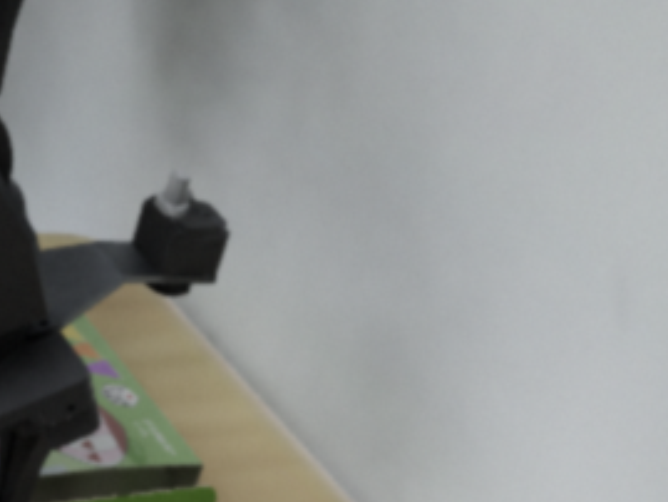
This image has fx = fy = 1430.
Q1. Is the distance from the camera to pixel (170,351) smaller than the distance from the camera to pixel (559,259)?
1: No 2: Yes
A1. 1

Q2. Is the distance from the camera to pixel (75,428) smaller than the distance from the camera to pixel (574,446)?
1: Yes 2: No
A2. 1

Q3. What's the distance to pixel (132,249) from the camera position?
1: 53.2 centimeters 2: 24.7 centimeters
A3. 1

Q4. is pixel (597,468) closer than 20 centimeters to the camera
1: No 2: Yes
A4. 1

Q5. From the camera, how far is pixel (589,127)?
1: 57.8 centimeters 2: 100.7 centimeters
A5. 1

